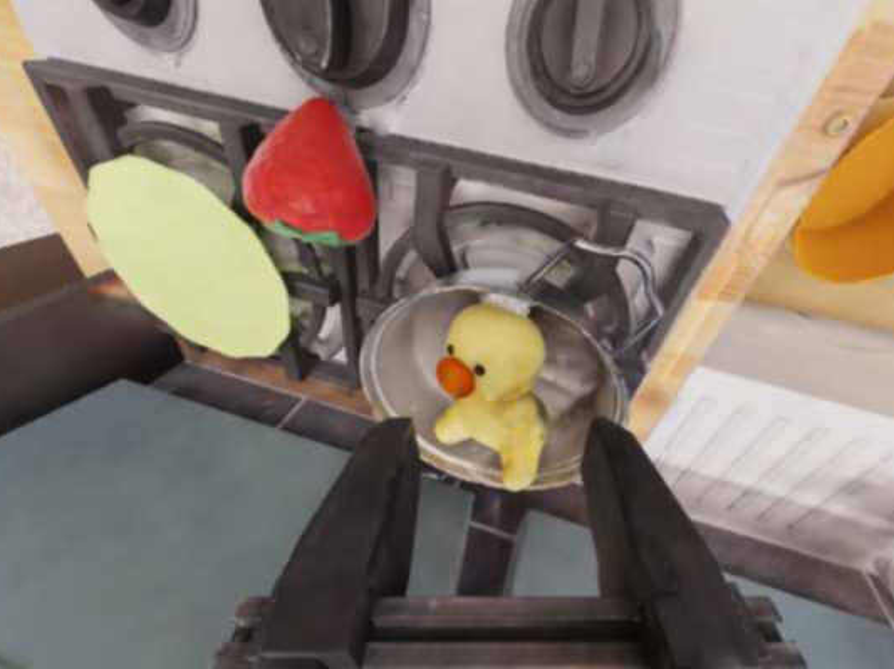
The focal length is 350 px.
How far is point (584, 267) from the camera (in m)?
0.126
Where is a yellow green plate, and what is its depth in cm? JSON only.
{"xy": [126, 205], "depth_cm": 15.0}
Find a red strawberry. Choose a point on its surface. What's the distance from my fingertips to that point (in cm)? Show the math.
Where the fingertips would meet: pixel (500, 449), depth ≈ 9.7 cm
Red strawberry: pixel (299, 155), depth ≈ 10.3 cm
Ahead = object depth - fingertip depth = 10.3 - 9.7 = 0.6 cm
Right of the fingertips ≈ -5.8 cm
Down from the fingertips ≈ -8.4 cm
Straight-line distance = sqrt(ahead^2 + right^2 + down^2) = sqrt(0.6^2 + (-5.8)^2 + (-8.4)^2) = 10.2 cm
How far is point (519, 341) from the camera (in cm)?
11.3
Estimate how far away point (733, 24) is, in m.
0.095
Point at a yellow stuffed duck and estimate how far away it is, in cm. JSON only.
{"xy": [509, 342], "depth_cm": 11.3}
